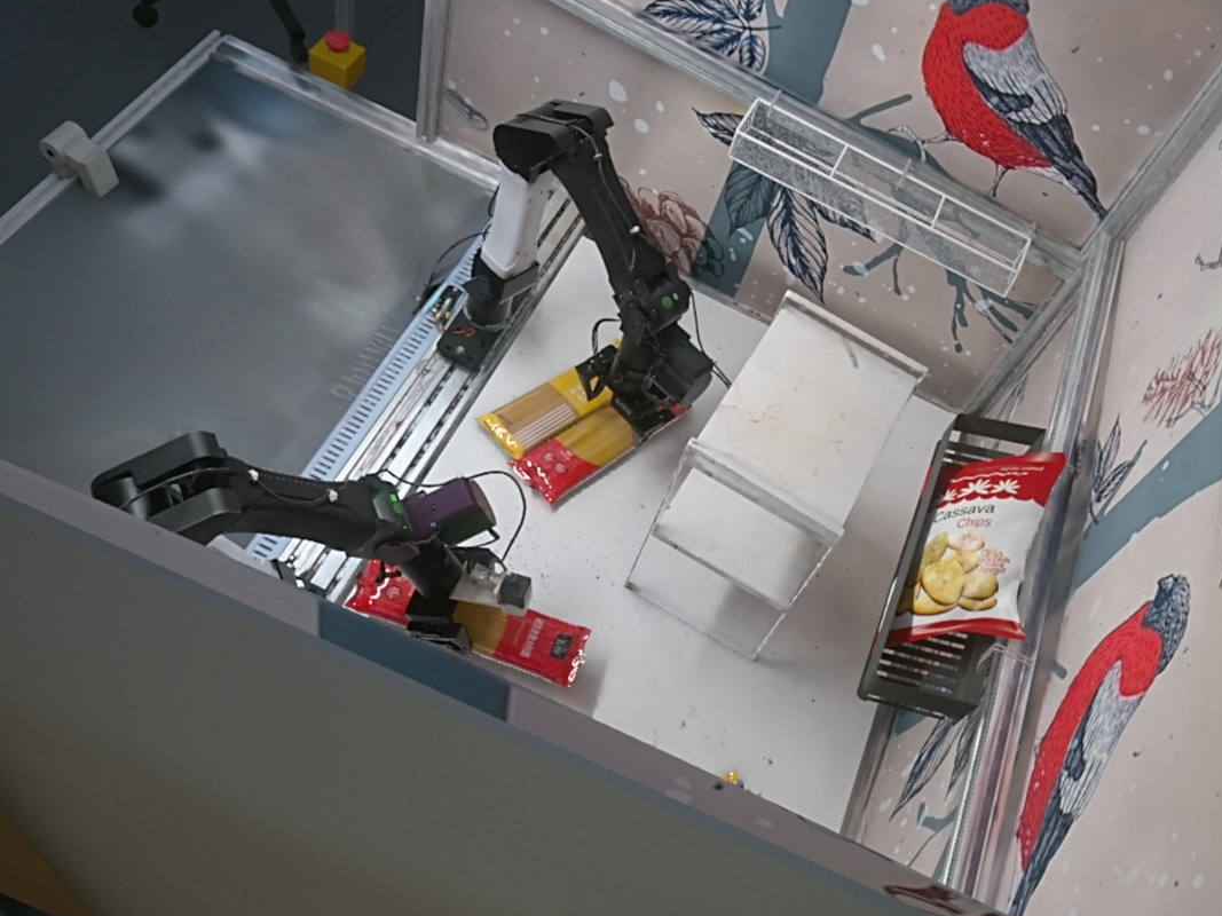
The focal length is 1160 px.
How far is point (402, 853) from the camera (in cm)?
64.7
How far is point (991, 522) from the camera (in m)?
1.273
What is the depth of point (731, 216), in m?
1.863
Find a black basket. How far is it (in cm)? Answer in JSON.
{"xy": [979, 654], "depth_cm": 123.9}
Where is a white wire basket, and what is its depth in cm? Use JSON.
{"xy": [1018, 259], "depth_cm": 167.8}
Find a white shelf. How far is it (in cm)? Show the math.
Location: (829, 397)
Edges: (699, 435), (846, 518)
Apparent size = sqrt((846 - 699)^2 + (518 - 435)^2) = 169 px
Real size ≈ 19.5 cm
Depth = focal length * real size / apparent size = 1160 * 19.5 / 169 = 133.8 cm
